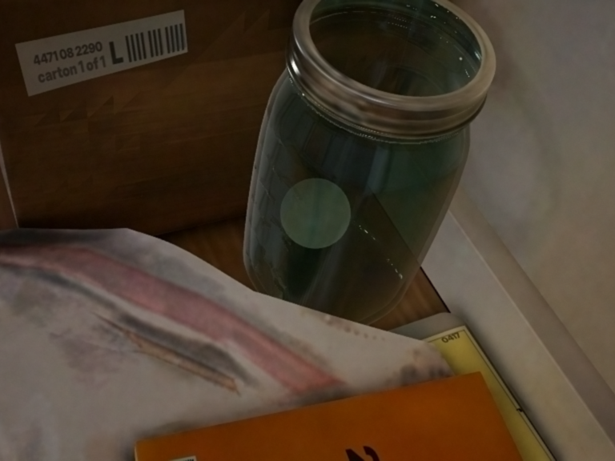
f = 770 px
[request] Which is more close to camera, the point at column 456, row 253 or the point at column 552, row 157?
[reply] the point at column 552, row 157
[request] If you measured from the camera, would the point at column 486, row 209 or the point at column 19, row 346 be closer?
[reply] the point at column 19, row 346
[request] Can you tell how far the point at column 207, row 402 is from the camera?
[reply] 14.2 inches
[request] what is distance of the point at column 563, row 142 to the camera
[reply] 13.9 inches
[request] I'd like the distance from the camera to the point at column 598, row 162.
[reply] 13.2 inches
